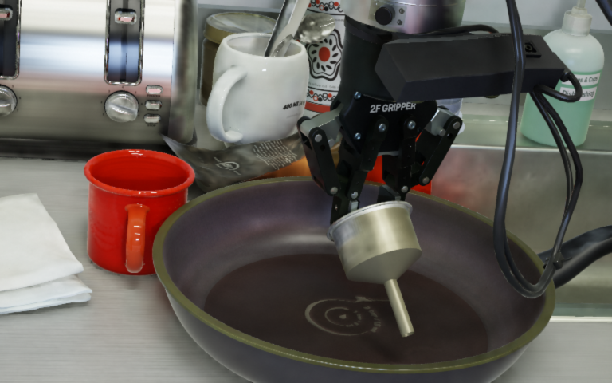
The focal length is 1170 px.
How far is pixel (525,251) from where the picture was taken in m? Round it. Reply in plain English. It's roughly 0.96 m from the lens.
Estimate the true distance between the long metal utensil at (298,12) and the red mug at (123,234). (Unit: m) Round it. Reply in plain English. My estimate is 0.40 m.
Nearer to camera: the long metal utensil at (298,12), or the red mug at (123,234)? Reply in plain English. The red mug is the nearer one.
The utensils at (317,21) from pixel (247,362), distance in m? Round it. Reply in plain English. Close to 0.56 m.
The utensils at (317,21) vs pixel (25,305): is the first one nearer the camera? No.
